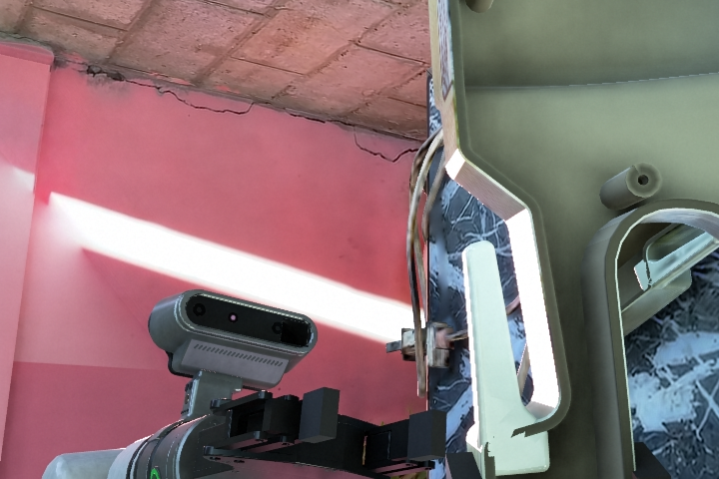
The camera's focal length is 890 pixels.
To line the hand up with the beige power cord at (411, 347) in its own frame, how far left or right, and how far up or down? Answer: 0.3 cm to the left, then 8.2 cm down
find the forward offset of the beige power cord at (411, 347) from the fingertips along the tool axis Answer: Approx. 37.0 cm
